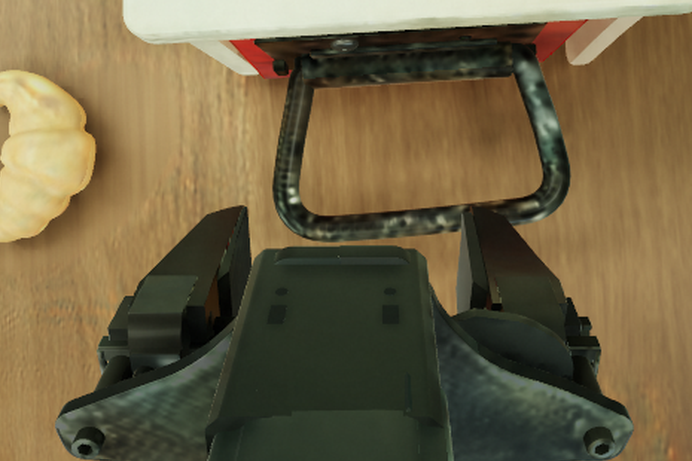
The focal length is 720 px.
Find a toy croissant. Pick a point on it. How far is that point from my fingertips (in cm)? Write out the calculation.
Where the fingertips would meet: pixel (355, 243), depth ≈ 18.9 cm
Toy croissant: pixel (54, 164), depth ≈ 26.3 cm
Forward = object depth − fingertip depth = 26.3 − 18.9 = 7.4 cm
Right of the fingertips ≈ -11.2 cm
Down from the fingertips ≈ -1.9 cm
Total distance = √(forward² + right² + down²) = √(7.4² + (-11.2)² + (-1.9)²) = 13.6 cm
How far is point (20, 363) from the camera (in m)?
0.280
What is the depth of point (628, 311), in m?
0.275
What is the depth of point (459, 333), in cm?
12.0
